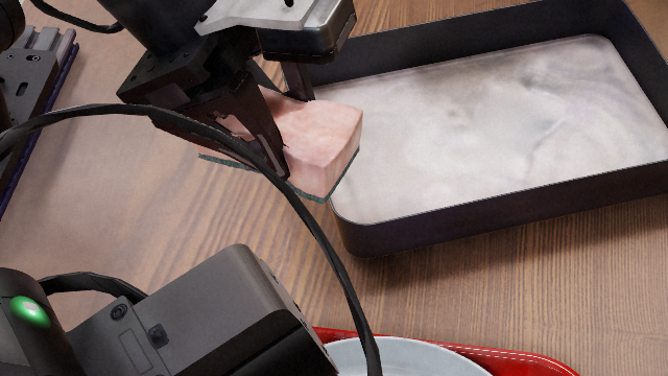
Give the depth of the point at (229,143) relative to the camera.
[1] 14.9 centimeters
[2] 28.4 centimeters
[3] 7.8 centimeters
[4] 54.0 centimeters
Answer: [4]
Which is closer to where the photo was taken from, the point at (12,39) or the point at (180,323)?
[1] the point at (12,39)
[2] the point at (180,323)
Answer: [2]
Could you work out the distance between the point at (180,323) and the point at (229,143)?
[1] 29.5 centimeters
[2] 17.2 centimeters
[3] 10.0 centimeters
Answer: [3]
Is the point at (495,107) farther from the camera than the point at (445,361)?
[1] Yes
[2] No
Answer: [1]
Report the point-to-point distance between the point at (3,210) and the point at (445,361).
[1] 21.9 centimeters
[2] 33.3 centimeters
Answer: [2]
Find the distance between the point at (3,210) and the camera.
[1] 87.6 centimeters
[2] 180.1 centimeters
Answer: [1]
